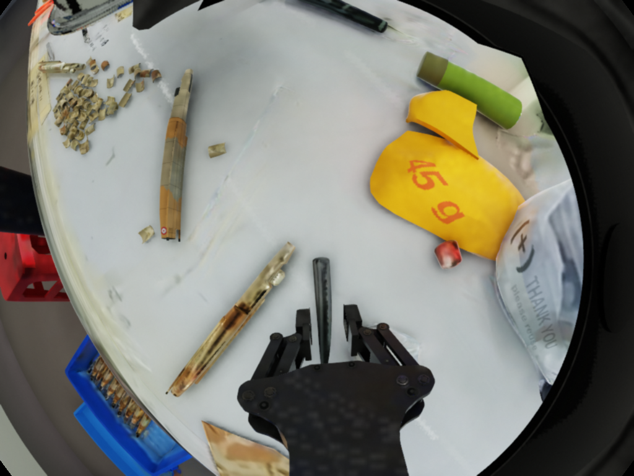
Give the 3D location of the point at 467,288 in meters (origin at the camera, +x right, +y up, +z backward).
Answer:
(0.131, -0.044, -0.203)

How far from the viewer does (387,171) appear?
19.5cm

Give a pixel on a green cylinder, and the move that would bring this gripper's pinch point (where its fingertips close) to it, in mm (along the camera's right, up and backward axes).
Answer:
[431, 74], offset (97, 197, -21)

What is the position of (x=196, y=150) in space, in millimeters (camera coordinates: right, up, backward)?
(-106, 77, -209)

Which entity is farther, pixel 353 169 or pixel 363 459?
pixel 353 169

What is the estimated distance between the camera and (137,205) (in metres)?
0.206

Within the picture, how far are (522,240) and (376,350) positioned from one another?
141 mm

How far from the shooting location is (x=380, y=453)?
0.242 ft

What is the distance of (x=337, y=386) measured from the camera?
0.106 m

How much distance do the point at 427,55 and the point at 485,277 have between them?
0.676 ft

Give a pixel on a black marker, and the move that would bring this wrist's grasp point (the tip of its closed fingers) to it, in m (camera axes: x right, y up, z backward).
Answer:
[365, 20], offset (0.044, 0.274, -0.035)

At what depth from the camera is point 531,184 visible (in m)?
0.211

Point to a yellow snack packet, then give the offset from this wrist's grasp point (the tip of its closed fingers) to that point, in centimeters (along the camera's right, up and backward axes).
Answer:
(455, 179), offset (10.1, 9.5, -1.2)

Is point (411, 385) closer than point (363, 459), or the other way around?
point (363, 459)

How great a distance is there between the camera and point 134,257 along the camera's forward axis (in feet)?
0.666

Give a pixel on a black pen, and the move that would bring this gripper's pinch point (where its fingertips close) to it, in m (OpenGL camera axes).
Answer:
[320, 294], offset (-0.004, 0.008, -0.025)

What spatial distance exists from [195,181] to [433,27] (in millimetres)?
310

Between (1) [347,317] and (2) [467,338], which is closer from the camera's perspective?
(1) [347,317]

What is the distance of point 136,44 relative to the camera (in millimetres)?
218

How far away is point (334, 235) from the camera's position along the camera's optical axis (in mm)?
206

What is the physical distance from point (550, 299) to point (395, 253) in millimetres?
145
